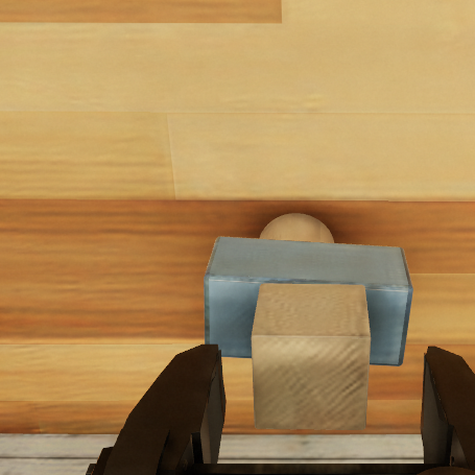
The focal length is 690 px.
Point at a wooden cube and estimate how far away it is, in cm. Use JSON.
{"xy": [304, 325], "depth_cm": 17.7}
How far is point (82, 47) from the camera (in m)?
0.22
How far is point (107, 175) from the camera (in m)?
0.24
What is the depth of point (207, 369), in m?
0.17
